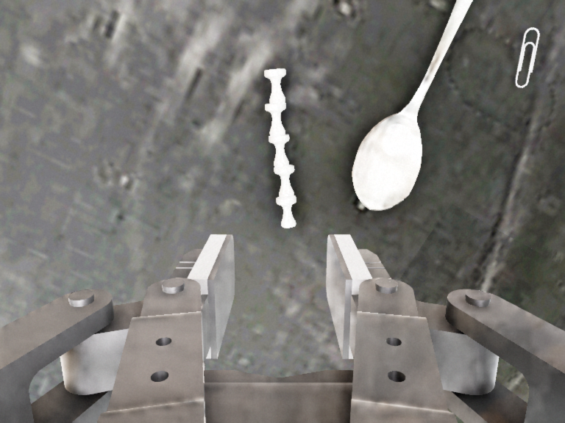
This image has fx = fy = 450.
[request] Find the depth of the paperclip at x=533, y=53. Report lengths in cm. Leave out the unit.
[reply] 21.7
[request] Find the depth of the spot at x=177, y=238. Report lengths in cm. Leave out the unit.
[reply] 24.1
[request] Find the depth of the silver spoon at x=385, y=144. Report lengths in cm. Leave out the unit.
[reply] 22.7
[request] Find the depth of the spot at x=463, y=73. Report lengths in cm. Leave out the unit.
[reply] 22.0
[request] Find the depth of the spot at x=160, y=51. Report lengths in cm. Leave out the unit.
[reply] 21.6
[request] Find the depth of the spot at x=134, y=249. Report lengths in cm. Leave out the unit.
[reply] 24.2
